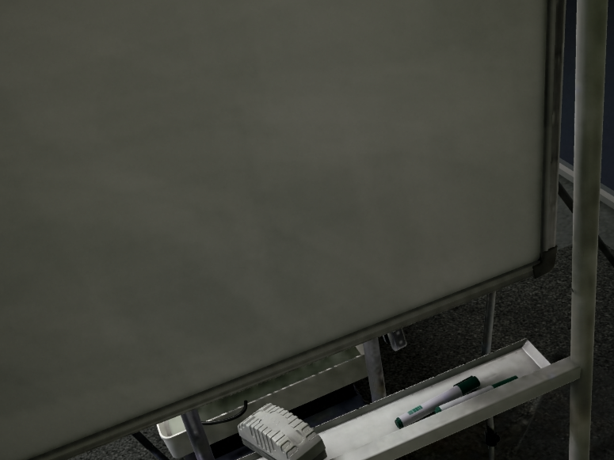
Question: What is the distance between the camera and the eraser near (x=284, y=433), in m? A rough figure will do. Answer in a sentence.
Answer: From the lens, the eraser near (x=284, y=433) is about 0.99 meters away.

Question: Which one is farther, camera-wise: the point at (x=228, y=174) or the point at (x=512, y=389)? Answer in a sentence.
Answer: Comparing the point at (x=512, y=389) and the point at (x=228, y=174), the more distant object is the point at (x=512, y=389).

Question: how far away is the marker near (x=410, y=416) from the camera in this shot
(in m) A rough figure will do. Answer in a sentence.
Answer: The estimated depth of the marker near (x=410, y=416) from the camera is 1.05 meters.

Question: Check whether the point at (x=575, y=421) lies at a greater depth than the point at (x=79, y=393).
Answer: yes

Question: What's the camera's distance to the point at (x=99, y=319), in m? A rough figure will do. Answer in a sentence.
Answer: The point at (x=99, y=319) appears at a camera distance of 0.75 meters.

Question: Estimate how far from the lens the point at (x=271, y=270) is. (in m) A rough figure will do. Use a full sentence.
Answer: The camera's distance to the point at (x=271, y=270) comes out to 0.80 meters.

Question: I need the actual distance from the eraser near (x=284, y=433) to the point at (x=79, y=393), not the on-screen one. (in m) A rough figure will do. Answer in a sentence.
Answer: The segment joining the eraser near (x=284, y=433) and the point at (x=79, y=393) has a length of 0.31 meters.

